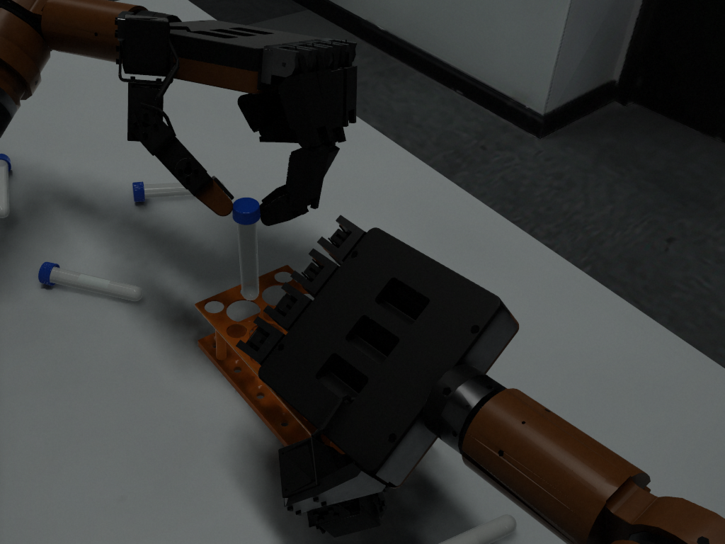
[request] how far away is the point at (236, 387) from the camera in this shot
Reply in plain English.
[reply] From where the picture was taken, the point at (236, 387) is about 73.0 centimetres away.
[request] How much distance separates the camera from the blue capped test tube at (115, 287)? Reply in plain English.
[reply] The blue capped test tube at (115, 287) lies at roughly 80.0 centimetres from the camera.
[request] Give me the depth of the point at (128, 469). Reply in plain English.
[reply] The distance between the lens and the point at (128, 469) is 66.2 centimetres.
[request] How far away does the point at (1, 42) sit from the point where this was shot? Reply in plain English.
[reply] The point at (1, 42) lies at roughly 71.0 centimetres from the camera.
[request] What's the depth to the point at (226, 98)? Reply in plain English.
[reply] The point at (226, 98) has a depth from the camera of 112.3 centimetres.
